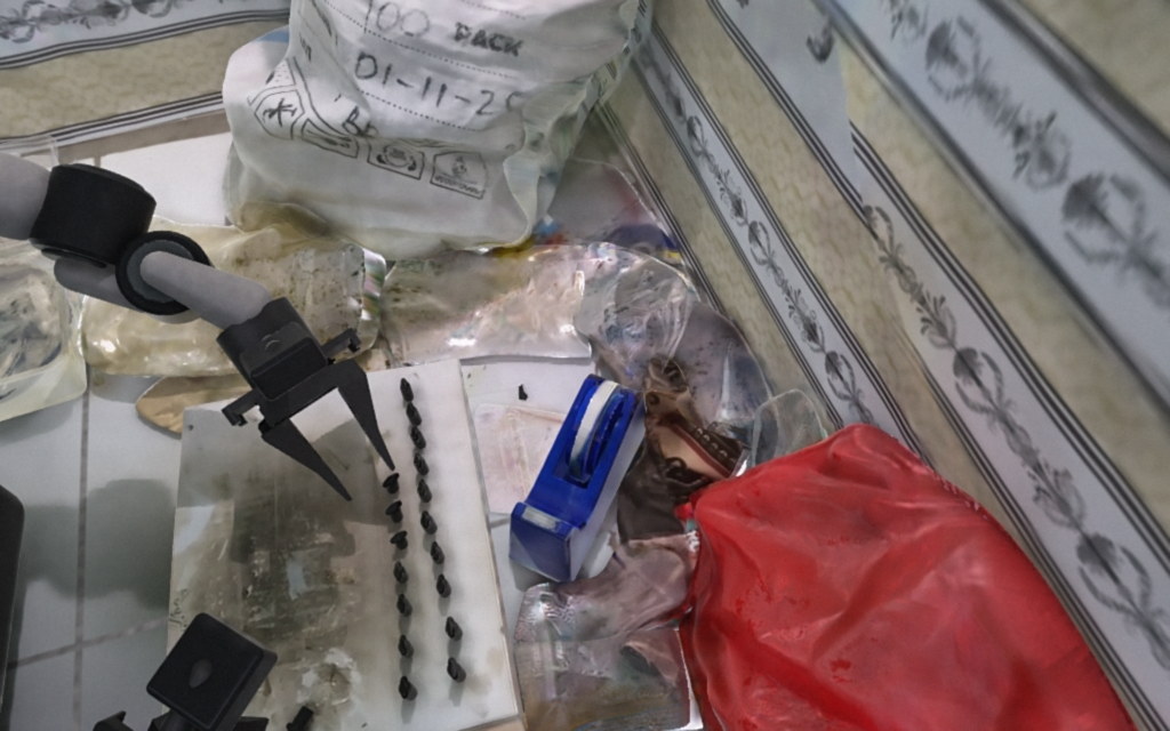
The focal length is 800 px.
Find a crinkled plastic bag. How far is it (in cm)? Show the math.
Pixel: (658, 305)
Endpoints: (582, 295), (679, 341)
Size in the image = √((679 - 582)² + (341 - 295)²) = 107 px
True size ≈ 11.5 cm
Depth = focal length × true size / size in the image = 800 × 11.5 / 107 = 86.0 cm
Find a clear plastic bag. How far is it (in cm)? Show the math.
Pixel: (533, 281)
Endpoints: (380, 309), (581, 300)
Size in the image = √((581 - 380)² + (309 - 300)²) = 201 px
True size ≈ 20.5 cm
Depth = focal length × true size / size in the image = 800 × 20.5 / 201 = 81.6 cm
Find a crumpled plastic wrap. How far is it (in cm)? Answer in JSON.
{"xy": [634, 592], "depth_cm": 67.0}
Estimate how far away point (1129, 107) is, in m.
0.327
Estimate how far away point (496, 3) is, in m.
0.663
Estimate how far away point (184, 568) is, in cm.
59.1
